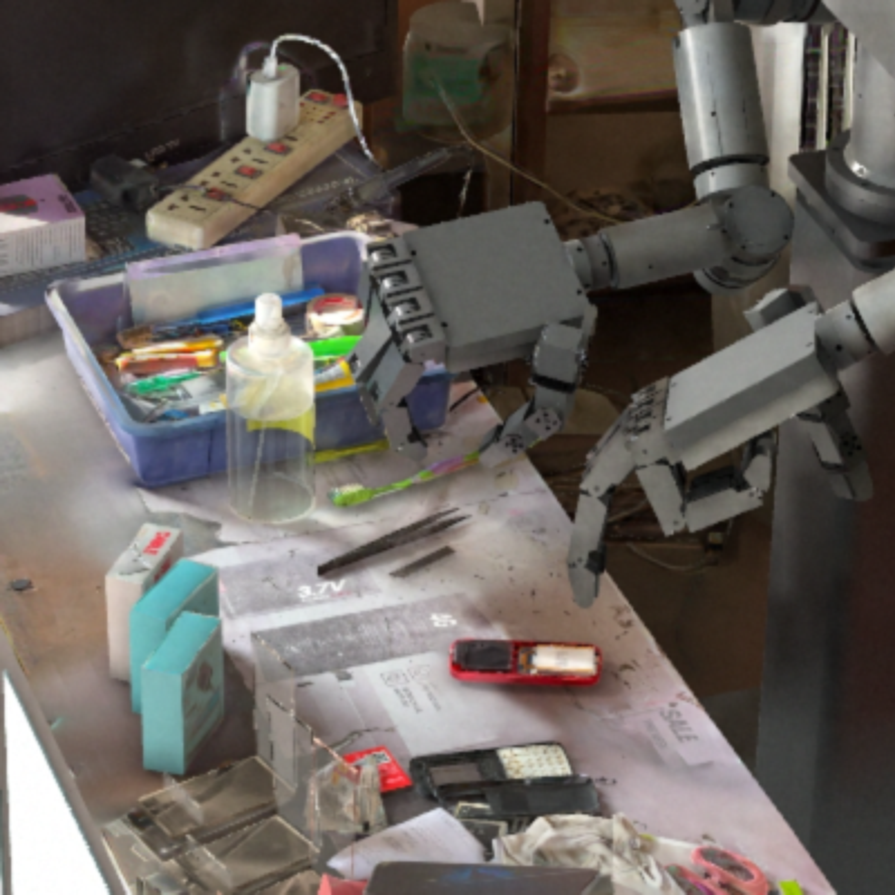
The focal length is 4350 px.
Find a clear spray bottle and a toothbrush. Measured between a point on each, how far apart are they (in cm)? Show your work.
Clear spray bottle: at (269, 379), depth ≈ 334.8 cm
Toothbrush: at (343, 495), depth ≈ 343.7 cm
Gap across the image ≈ 10.3 cm
Depth gap = 343.7 - 334.8 = 8.9 cm
Straight-line distance = √(gap across the image² + depth gap²) = √(10.3² + 8.9²) = 13.6 cm
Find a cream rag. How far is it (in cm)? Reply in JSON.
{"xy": [629, 864], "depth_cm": 300.1}
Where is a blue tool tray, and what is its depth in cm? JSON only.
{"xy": [97, 305], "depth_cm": 360.5}
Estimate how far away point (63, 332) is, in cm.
359.0
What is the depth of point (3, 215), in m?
3.656
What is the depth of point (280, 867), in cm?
303.4
